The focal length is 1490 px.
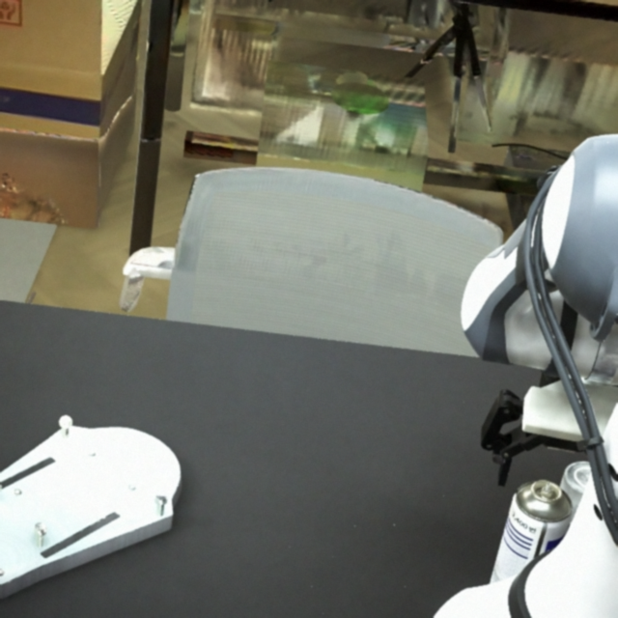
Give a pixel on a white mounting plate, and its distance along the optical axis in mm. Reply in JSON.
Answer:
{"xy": [76, 480], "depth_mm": 1645}

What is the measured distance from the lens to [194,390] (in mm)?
1828

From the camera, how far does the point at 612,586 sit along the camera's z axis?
0.873 metres

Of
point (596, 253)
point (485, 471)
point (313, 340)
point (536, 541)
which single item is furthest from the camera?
point (313, 340)

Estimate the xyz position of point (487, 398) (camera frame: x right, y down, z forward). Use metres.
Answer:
(0.225, 0.113, 1.886)

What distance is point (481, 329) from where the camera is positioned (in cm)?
122.8

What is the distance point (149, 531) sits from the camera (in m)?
1.610

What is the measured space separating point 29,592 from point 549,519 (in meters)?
0.536

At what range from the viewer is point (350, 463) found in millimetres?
1754

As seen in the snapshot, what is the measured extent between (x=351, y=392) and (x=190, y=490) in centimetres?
27.6

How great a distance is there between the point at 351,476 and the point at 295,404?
13.9 cm

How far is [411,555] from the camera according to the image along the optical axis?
1644 millimetres

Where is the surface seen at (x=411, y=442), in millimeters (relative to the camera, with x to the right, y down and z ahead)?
(124, 161, 1798)

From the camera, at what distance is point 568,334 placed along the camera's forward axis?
1.213m

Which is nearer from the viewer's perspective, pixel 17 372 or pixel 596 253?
pixel 596 253

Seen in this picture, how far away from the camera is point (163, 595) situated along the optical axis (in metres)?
1.553

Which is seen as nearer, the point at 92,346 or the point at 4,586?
the point at 4,586

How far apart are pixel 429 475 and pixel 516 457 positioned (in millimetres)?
119
